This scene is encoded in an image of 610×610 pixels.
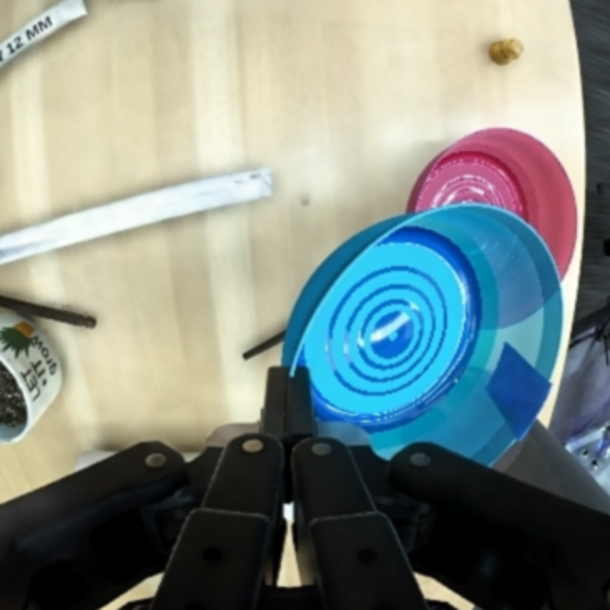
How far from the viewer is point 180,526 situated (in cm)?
6.6

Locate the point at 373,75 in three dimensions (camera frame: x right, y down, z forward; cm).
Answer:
(4.3, -14.0, 21.6)

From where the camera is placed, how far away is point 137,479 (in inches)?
2.44

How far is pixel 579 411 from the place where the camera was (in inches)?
21.72

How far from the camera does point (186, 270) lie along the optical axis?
24.4cm

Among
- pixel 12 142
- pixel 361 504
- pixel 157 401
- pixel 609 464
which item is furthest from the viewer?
pixel 609 464

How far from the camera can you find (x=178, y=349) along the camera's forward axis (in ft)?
0.857

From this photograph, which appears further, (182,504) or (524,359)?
(524,359)

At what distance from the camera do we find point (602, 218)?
129.3 cm

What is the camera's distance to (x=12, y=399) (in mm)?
221

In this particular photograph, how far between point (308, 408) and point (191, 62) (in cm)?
21.3

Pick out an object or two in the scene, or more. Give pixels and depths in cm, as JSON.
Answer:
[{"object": "white plant pot", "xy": [20, 361], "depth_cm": 20.6}, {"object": "long white strip", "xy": [191, 198], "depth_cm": 21.7}]

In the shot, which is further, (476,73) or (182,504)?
(476,73)

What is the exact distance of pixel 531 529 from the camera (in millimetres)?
50

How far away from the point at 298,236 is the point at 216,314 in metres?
0.073

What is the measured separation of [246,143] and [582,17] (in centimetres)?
174.7

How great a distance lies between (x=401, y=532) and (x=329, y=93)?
22.7 centimetres

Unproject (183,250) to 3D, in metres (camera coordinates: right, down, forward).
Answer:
(-0.075, -0.034, 0.240)
